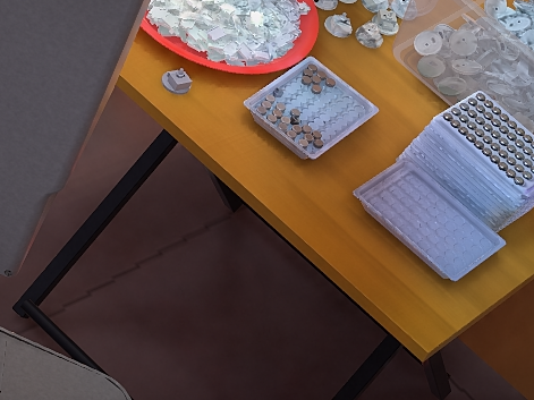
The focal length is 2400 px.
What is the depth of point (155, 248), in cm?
315.4
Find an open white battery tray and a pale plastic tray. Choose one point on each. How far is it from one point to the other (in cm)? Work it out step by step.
Open white battery tray: at (346, 112), depth ≈ 260.5 cm
Pale plastic tray: at (403, 192), depth ≈ 254.7 cm
Difference in the image plane ≈ 10.1 cm
Depth difference = 260.5 − 254.7 = 5.8 cm
Total distance = √(difference in the image plane² + depth difference²) = √(10.1² + 5.8²) = 11.6 cm
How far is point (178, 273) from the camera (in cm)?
313.6
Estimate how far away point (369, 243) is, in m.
2.497
